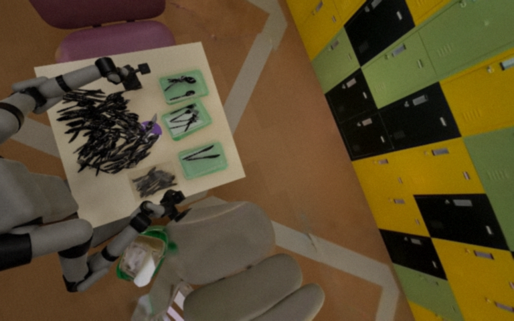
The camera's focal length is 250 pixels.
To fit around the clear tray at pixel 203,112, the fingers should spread 15 centimeters.
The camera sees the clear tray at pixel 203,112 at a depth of 132 centimeters.
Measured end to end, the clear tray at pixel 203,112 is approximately 23 centimeters.
